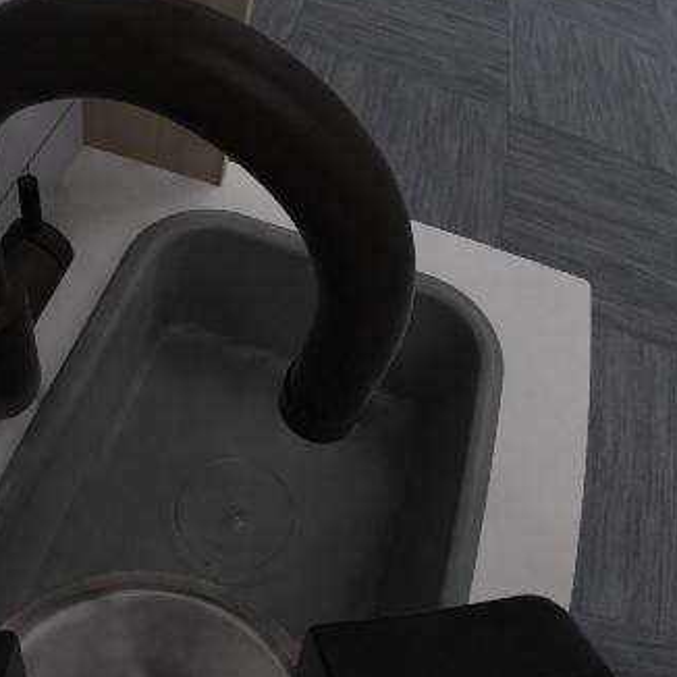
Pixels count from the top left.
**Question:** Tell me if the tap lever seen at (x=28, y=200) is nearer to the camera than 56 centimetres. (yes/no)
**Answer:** yes

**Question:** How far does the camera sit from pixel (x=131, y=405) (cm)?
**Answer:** 35.3

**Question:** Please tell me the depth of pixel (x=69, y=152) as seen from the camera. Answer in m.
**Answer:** 0.336

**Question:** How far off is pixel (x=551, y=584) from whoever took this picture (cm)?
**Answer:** 28.9

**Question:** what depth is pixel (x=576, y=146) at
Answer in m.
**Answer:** 1.513

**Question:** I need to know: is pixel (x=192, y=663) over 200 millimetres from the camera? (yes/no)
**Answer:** no

